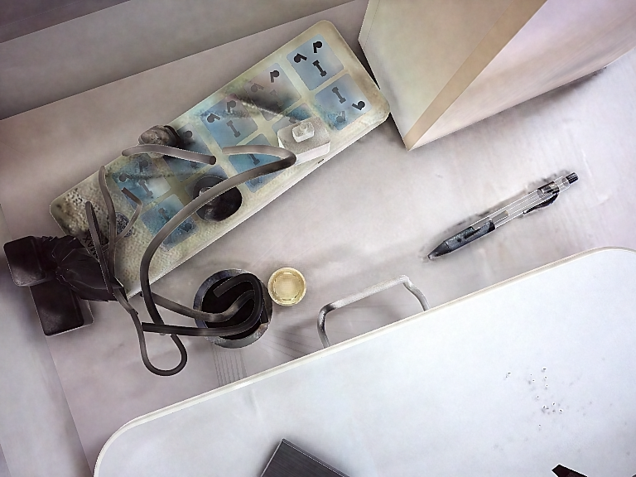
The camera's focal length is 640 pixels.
which one closer to camera, pixel <500, 42> or the cream bottle cap at <284, 283>? pixel <500, 42>
What's the z-distance of the black adapter at <52, 298> from the camera, in mm? Just the number. 492
The black adapter at <52, 298> from the pen at <485, 228>, distance, in mm? Just the number. 348
What's the camera depth reading for pixel <482, 40>, in mm? Just the number. 318
Give me the depth of pixel <330, 445>. Measure in mm. Just the number. 467
Where along the depth axis is pixel <584, 170>, counting from the camera, in mm? Just the number. 548
Quick one: depth of the pen at <485, 228>, in mm? Just the number. 530
